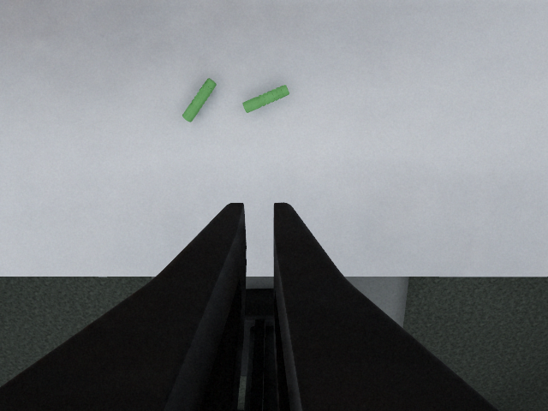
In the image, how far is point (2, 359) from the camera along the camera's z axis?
1077 mm

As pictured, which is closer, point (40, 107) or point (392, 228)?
point (40, 107)

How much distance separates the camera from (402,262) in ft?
0.875

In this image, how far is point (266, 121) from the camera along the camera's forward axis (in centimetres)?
23.0

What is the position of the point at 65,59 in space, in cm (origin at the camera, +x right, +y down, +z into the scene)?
(-10.6, -7.4, 21.7)

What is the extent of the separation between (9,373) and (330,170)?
1201mm

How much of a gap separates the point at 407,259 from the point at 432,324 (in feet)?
2.826

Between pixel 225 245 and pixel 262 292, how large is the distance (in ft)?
2.295

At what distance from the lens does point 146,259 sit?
10.46 inches

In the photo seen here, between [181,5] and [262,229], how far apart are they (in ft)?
0.419

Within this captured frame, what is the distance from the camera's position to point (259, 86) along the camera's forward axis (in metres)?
0.223

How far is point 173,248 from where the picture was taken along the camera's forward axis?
0.862 ft

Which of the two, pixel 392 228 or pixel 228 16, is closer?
pixel 228 16

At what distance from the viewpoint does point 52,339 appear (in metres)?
1.051

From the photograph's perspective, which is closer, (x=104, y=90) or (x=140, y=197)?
(x=104, y=90)

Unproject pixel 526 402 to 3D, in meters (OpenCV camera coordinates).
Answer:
(0.673, 0.524, 1.139)

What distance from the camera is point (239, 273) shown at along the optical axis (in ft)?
0.229

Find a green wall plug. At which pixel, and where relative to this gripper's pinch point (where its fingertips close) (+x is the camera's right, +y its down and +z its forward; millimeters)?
[197, 99], offset (-37, -59, 134)
